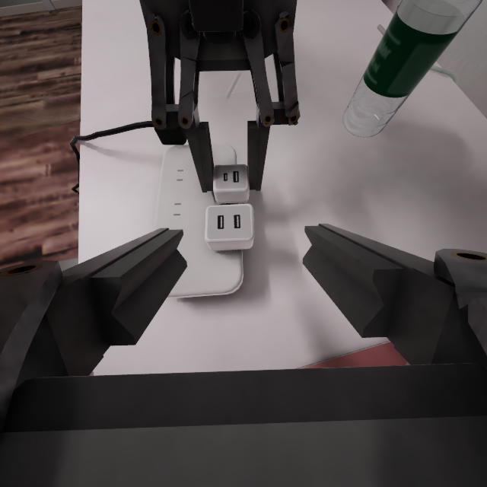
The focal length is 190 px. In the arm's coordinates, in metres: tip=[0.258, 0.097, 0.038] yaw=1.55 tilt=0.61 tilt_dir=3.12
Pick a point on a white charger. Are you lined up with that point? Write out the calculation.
White charger: at (237, 230)
Where the gripper would land if lowered straight down: (244, 275)
Offset right in the image: about -0.006 m
Offset up in the image: about 0.026 m
Image right, in the arm's axes = (cos(yaw), sin(yaw)) = (cos(1.55), sin(1.55)) = (0.021, 1.000)
Image up, in the arm's axes = (-sin(yaw), cos(yaw)) = (-1.000, 0.021)
Move = offset right * image right + offset up * image up = -0.006 * (0.021, 1.000) + 0.026 * (-1.000, 0.021) = (-0.026, -0.005) m
Target = tip + move = (0.258, 0.097) + (-0.026, -0.005) = (0.232, 0.092) m
Distance to move = sqrt((-0.026)^2 + (-0.005)^2) = 0.026 m
Lined up (within 0.02 m)? 0.026 >= 0.02, so no
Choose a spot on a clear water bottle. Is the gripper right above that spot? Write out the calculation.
Clear water bottle: at (413, 48)
Where the gripper would land if lowered straight down: (244, 275)
Offset right in the image: about 0.168 m
Offset up in the image: about 0.194 m
Image right, in the arm's axes = (cos(yaw), sin(yaw)) = (cos(1.55), sin(1.55)) = (0.021, 1.000)
Image up, in the arm's axes = (-sin(yaw), cos(yaw)) = (-1.000, 0.021)
Move = offset right * image right + offset up * image up = 0.168 * (0.021, 1.000) + 0.194 * (-1.000, 0.021) = (-0.190, 0.172) m
Target = tip + move = (0.258, 0.097) + (-0.190, 0.172) = (0.068, 0.269) m
Distance to move = sqrt((-0.190)^2 + 0.172^2) = 0.256 m
Lined up (within 0.02 m)? 0.256 >= 0.02, so no
